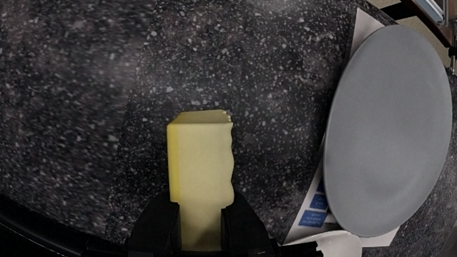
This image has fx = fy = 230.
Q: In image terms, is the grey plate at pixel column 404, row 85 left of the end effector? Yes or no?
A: no
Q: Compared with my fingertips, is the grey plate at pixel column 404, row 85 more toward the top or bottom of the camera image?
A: top
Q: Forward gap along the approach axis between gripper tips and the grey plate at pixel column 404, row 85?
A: 102 mm
